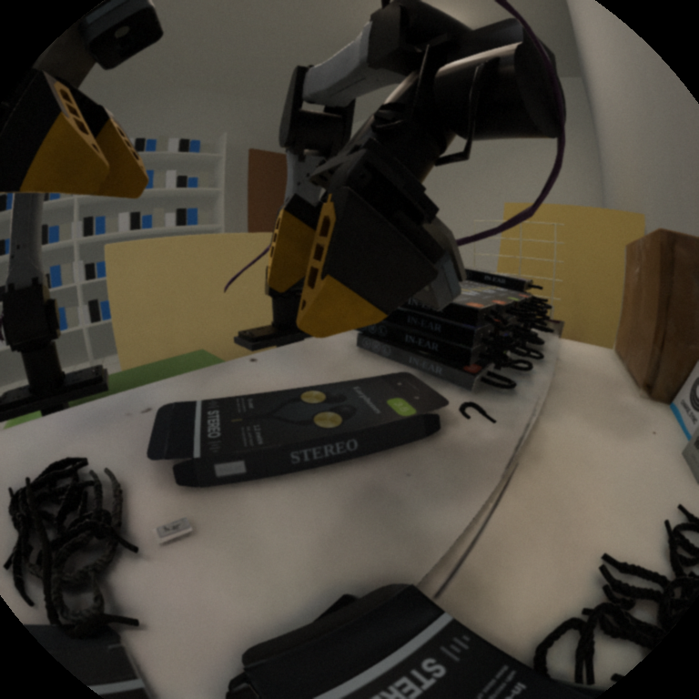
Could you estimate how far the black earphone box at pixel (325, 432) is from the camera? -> 19.0 centimeters.
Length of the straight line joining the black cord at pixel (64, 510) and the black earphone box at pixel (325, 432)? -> 18.0 centimeters.
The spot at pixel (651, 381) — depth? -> 24.2 centimeters.
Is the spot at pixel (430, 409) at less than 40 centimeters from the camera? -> Yes.
